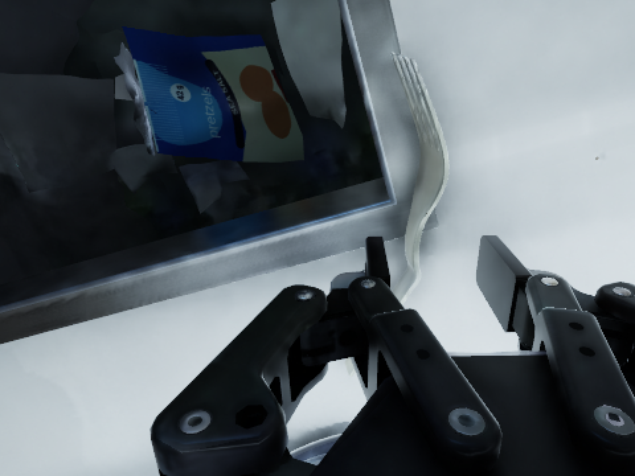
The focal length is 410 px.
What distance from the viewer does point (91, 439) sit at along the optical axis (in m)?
0.247

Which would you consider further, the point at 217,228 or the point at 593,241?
the point at 217,228

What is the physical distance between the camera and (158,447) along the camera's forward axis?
0.074 meters

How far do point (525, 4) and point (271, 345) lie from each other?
0.155m

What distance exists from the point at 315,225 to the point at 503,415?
0.410 ft

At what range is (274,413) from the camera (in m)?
0.077

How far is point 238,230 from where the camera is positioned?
0.701 feet

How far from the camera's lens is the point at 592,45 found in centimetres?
15.3

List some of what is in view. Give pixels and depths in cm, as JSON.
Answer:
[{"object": "cream fork", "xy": [431, 147], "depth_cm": 15.9}]

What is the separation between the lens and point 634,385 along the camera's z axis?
105 millimetres

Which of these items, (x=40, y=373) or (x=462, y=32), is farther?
(x=40, y=373)

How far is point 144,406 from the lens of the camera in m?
0.235

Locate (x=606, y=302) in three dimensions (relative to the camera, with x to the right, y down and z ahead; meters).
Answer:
(0.081, 0.018, 0.107)

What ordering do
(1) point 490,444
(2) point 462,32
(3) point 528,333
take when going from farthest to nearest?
1. (2) point 462,32
2. (3) point 528,333
3. (1) point 490,444

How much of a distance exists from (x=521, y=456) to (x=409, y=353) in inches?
1.04

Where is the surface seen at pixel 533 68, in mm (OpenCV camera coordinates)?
(87, -69, 158)

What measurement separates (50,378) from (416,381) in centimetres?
22.7

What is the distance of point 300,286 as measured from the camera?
0.121 meters
